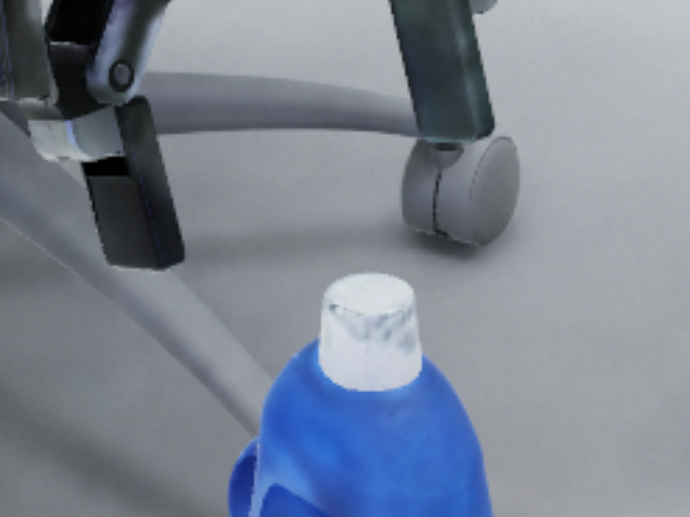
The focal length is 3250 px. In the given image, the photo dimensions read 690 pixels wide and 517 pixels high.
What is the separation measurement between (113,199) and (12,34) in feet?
0.172

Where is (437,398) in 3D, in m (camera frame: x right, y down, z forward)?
(0.020, 0.031, 0.722)

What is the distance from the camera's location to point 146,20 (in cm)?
68.2

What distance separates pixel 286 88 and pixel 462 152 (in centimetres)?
12.7

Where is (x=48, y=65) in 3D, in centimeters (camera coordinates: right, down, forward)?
(-6.1, -3.9, 66.8)

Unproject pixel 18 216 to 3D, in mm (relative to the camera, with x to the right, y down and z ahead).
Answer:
(-172, -22, 1717)

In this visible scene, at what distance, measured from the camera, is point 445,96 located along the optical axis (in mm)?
749

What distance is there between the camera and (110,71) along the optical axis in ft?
2.219

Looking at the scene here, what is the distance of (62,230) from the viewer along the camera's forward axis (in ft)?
5.548

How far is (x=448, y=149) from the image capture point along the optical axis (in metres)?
1.923

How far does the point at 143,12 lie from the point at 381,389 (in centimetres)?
10.1

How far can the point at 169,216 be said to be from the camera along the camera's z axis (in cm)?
69.2

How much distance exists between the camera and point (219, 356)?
1.629m

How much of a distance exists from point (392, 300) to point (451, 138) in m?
0.054

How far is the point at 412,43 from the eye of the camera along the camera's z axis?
2.467ft

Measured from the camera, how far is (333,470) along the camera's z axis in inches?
28.29
